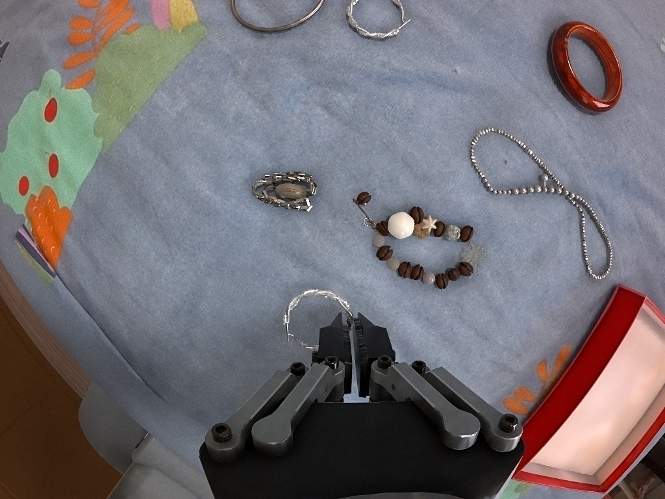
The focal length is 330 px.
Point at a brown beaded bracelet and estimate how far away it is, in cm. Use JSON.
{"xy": [472, 259], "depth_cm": 22.1}
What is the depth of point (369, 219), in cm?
22.2
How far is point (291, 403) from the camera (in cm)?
8.9
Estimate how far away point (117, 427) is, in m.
0.597
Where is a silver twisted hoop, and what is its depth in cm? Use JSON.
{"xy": [312, 347], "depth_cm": 18.9}
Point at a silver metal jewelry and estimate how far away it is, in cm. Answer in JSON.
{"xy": [299, 195], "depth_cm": 21.6}
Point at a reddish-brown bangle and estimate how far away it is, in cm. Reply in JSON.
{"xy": [572, 84], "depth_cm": 17.5}
